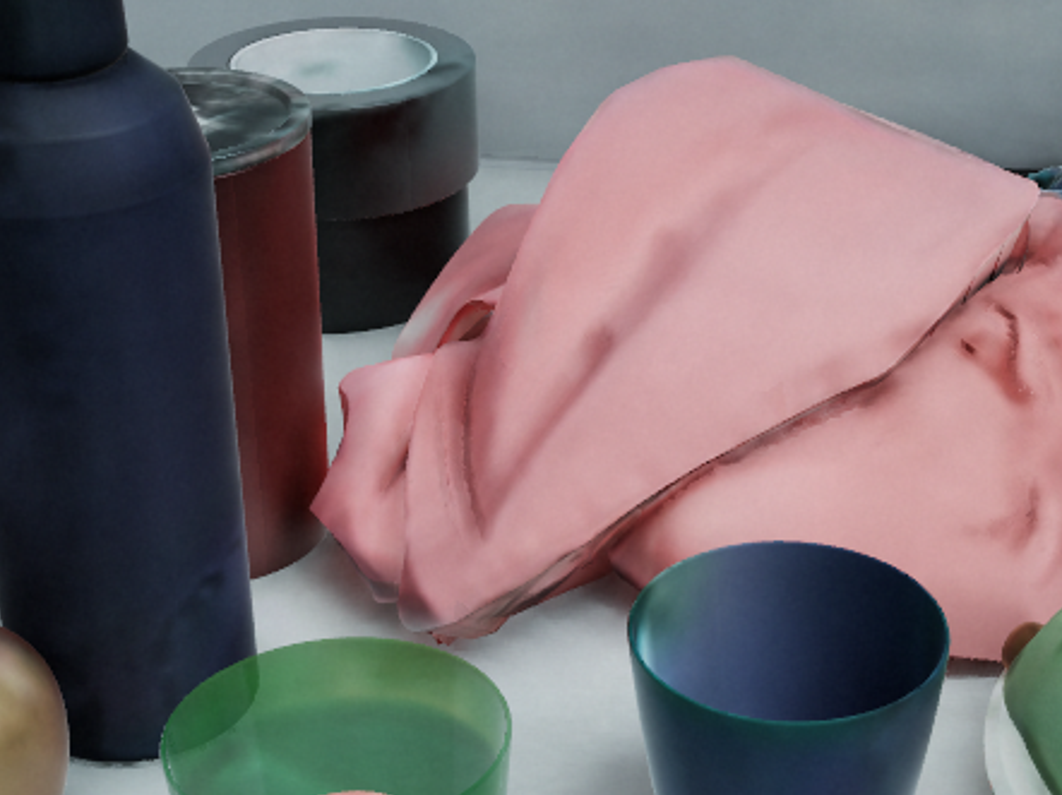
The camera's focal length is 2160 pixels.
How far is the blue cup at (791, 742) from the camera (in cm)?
51.6
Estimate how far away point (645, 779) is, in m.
0.602
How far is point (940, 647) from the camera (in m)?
0.525
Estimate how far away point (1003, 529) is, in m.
0.657
